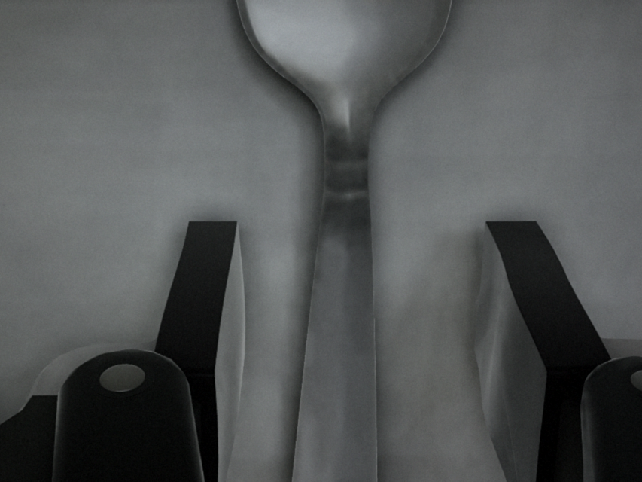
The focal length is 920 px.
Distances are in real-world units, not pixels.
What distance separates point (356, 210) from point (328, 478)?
50 millimetres

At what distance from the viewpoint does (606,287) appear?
5.75 inches

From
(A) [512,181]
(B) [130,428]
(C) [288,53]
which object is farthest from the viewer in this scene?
(A) [512,181]

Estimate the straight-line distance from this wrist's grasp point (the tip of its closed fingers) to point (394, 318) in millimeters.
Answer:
21

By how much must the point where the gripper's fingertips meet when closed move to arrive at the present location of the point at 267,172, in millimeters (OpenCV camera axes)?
(-13, -16, 5)

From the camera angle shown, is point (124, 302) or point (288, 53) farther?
point (124, 302)

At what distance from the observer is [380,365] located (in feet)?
0.501

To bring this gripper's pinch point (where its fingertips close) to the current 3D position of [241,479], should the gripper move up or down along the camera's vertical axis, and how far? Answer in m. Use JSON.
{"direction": "down", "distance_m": 0.035}

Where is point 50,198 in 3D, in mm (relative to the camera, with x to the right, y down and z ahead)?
(-39, -6, 133)

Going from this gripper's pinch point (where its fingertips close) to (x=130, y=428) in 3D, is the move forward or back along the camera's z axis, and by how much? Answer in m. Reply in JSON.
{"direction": "back", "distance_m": 0.052}

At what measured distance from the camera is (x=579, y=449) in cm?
9.1

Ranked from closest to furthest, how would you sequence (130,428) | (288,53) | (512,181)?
(130,428) < (288,53) < (512,181)

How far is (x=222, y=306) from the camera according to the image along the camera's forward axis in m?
0.102

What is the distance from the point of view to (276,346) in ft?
0.488

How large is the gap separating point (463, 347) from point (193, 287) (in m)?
0.062

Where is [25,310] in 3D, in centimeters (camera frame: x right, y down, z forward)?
(-4.5, 1.1, 14.1)

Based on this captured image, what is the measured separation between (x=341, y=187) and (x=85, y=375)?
0.159 feet

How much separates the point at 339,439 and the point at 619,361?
0.216 ft

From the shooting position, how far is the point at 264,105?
129 millimetres

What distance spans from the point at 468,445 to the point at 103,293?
69 millimetres

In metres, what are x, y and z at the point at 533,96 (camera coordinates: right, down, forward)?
(0.031, -0.021, 0.133)

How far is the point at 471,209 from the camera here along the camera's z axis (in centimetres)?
14.1

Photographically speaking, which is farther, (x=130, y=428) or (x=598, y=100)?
(x=598, y=100)

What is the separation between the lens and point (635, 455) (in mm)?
74

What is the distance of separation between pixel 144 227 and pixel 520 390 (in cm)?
6.2

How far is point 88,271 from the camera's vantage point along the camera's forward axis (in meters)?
0.139

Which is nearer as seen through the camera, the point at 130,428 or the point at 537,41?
the point at 130,428
